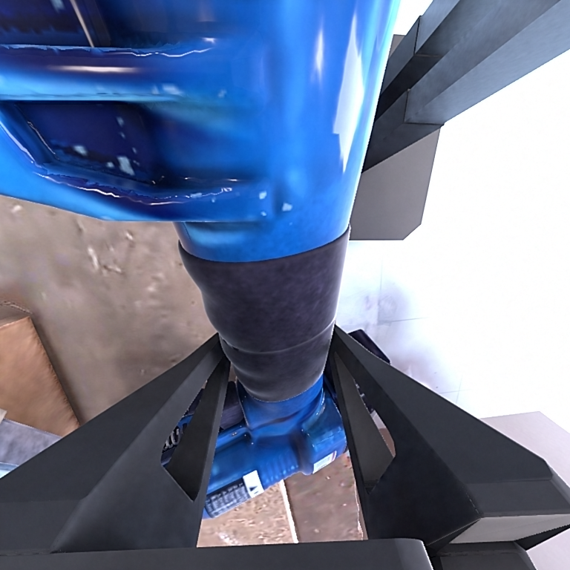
the surface at (293, 315) observed depth (cm): 6.0
depth at the surface at (45, 274) (cm): 15.7
estimated 3D distance, the surface at (293, 315) to the surface at (48, 326) (cm): 23.6
greater camera distance (the surface at (73, 217), the surface at (351, 505)): surface at (351, 505)
the surface at (360, 537) vs the surface at (134, 363) farther: surface at (360, 537)
depth to the surface at (48, 326) (cm): 17.0
point-to-point distance the surface at (73, 217)–the surface at (45, 274) (cm): 5.6
